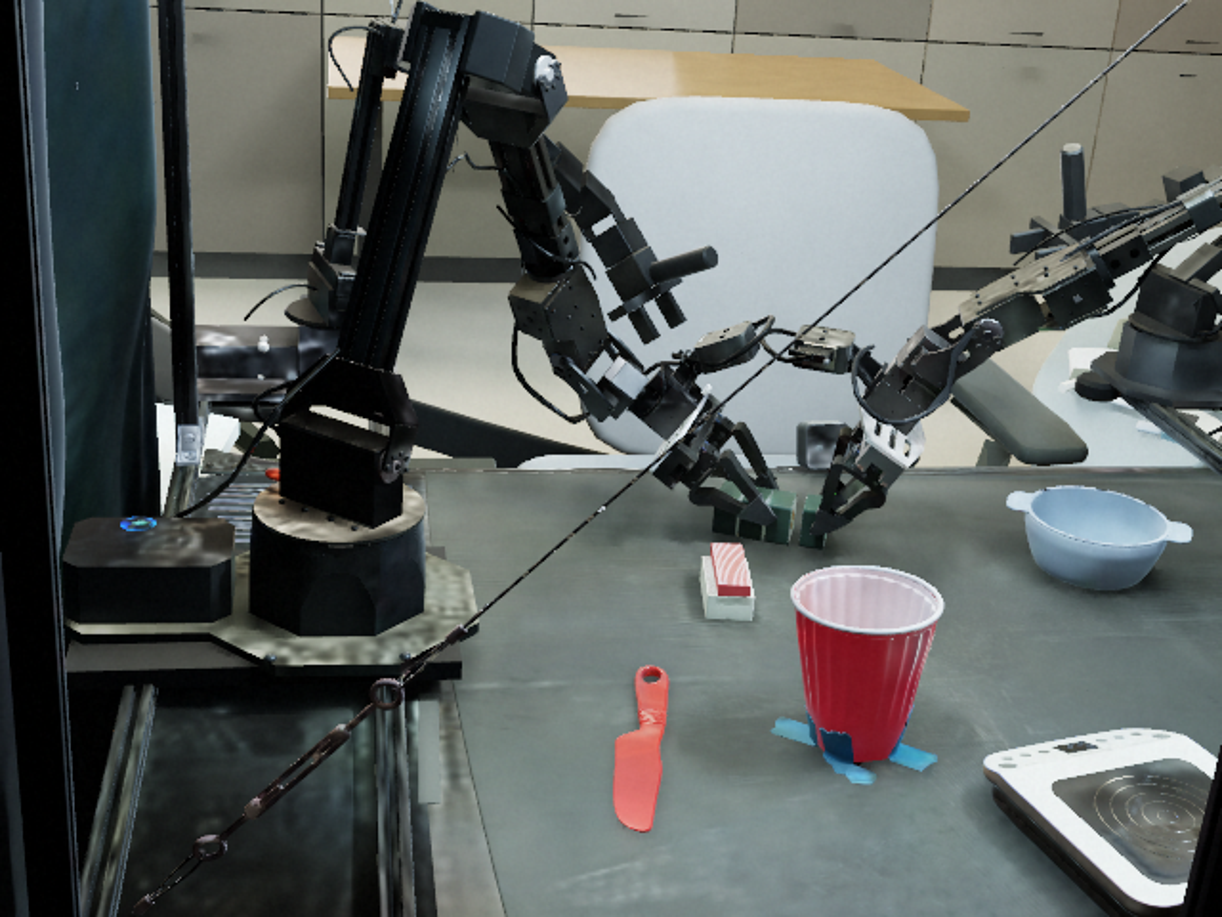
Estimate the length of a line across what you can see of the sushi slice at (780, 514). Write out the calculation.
Physical span ~ 4.8 cm
Edge pixels: (777, 544), (783, 491)
Span in the image = sqrt((783 - 777)**2 + (544 - 491)**2) = 53 px
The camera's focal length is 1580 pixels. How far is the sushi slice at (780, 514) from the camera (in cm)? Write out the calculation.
Depth = focal length * physical span / span in the image = 1580 * 4.8 / 53 = 143.1 cm
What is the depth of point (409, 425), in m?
1.113
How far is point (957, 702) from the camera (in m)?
1.166
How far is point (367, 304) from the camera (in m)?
1.121
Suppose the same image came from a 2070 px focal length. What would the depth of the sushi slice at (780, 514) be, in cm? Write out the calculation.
Depth = focal length * physical span / span in the image = 2070 * 4.8 / 53 = 187.5 cm
